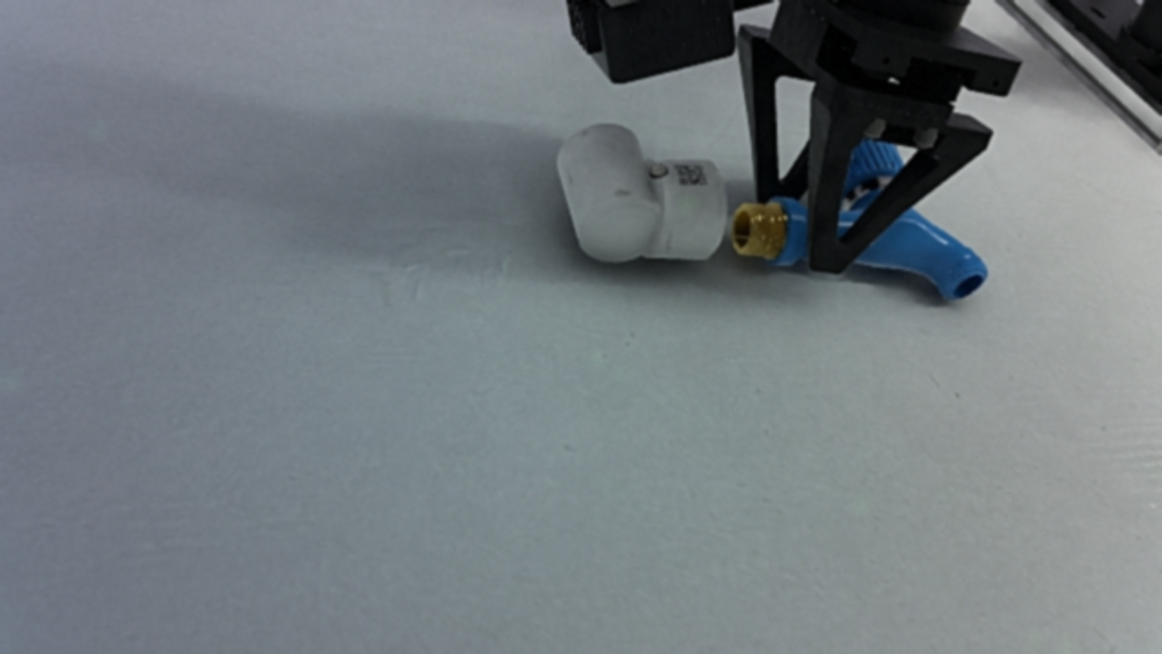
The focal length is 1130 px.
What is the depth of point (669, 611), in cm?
31.9
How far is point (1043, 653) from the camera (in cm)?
34.1
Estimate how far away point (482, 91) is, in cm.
52.3
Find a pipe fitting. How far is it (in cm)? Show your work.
Pixel: (656, 220)
Opposite edges: (564, 193), (725, 189)
Size in the image = sqrt((725 - 564)**2 + (193 - 189)**2) = 161 px
Actual size ~ 6.2 cm
Depth = focal length * actual size / size in the image = 1130 * 6.2 / 161 = 43.5 cm
